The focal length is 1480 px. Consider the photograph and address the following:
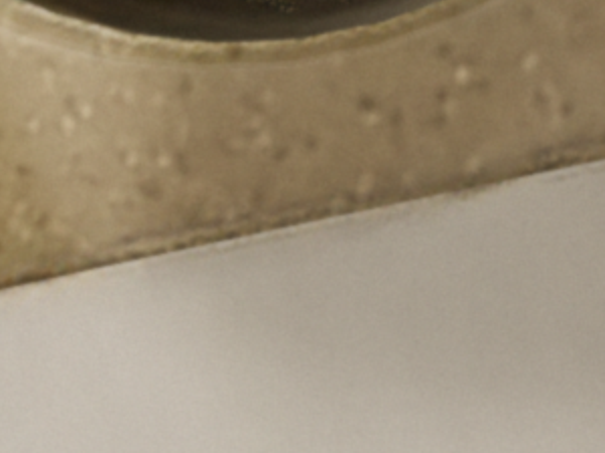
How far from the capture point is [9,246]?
8.12 inches

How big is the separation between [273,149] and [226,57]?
14 mm

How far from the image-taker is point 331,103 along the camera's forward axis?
201 millimetres

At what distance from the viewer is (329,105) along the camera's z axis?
201 millimetres

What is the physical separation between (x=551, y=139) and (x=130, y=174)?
0.057m

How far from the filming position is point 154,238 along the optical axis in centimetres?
20.4

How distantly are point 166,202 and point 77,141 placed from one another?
15 mm

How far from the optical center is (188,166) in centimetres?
20.3

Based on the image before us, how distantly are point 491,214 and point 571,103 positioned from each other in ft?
0.061

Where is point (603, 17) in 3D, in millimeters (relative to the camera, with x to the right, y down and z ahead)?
(40, -28, 197)

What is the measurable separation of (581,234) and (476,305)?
0.055 feet

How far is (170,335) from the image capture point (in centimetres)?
20.0

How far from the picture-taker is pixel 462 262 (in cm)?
19.6

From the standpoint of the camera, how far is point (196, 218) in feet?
0.667

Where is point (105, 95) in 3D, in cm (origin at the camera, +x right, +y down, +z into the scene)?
(-2.7, -1.8, 20.5)

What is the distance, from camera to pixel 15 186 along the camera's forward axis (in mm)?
206

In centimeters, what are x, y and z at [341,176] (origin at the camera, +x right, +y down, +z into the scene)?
(0.5, -0.7, 20.1)
